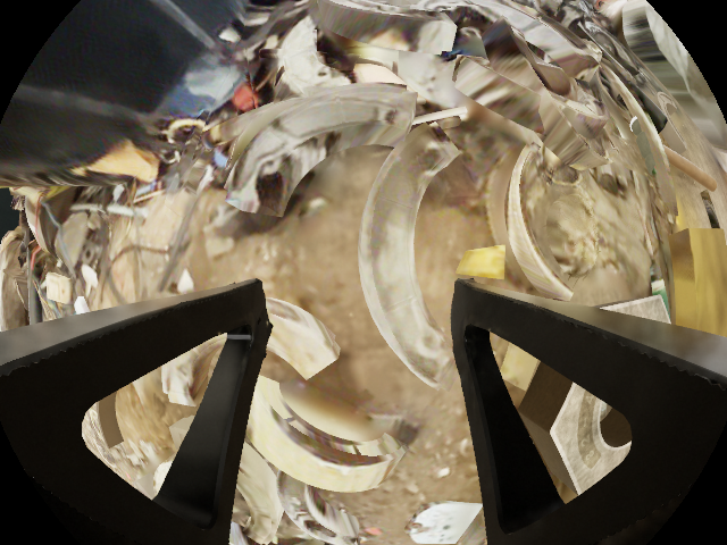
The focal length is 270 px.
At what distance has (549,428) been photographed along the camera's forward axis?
107 mm

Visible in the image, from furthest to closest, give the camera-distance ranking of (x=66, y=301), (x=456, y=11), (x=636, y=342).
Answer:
(x=66, y=301) > (x=456, y=11) > (x=636, y=342)

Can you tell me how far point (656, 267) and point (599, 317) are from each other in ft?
0.839

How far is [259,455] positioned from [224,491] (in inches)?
5.83

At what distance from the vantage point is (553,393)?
0.395ft

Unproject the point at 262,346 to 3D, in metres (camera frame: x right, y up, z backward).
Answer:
(-0.026, -0.019, -0.066)

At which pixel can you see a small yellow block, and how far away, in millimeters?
(479,262), 156 millimeters

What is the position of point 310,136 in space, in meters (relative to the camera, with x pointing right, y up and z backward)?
(-0.028, 0.072, -0.129)

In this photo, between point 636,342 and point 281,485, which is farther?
point 281,485

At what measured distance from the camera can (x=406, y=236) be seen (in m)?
0.136

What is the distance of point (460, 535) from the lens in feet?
0.422

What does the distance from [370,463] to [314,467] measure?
2.8cm

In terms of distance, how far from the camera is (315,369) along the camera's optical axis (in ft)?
0.440

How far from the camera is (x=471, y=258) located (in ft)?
0.510

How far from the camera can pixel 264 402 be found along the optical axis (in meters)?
0.121

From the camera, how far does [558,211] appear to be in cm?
14.7

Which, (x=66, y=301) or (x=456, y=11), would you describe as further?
(x=66, y=301)

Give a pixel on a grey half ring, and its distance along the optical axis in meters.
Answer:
[418, 329], 0.136 meters

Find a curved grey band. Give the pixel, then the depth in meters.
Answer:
(386,32), 0.116 meters

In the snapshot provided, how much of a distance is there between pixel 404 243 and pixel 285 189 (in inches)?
2.76

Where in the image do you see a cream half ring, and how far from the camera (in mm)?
(345, 458), 107 mm
